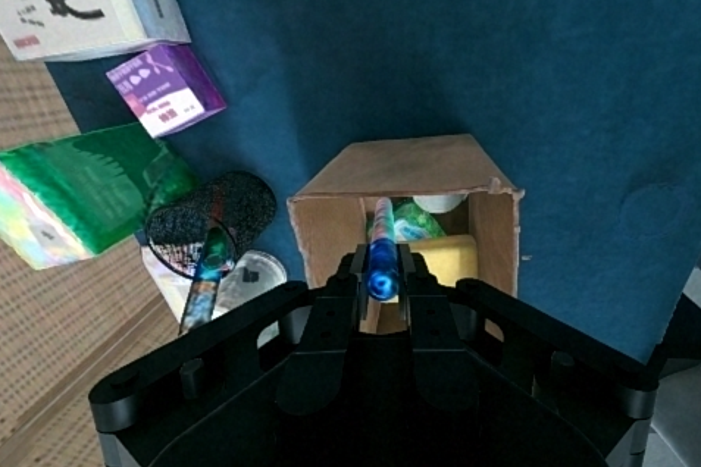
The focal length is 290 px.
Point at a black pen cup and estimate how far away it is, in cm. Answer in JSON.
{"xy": [256, 206], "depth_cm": 31.1}
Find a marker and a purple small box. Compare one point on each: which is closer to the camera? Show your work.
Marker: at (381, 219), depth ≈ 20.7 cm
Purple small box: at (150, 93), depth ≈ 27.3 cm
Compare the depths: 20.7 < 27.3
Closer: marker
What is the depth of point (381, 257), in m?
0.144
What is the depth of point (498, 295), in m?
0.101
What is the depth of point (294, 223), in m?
0.183
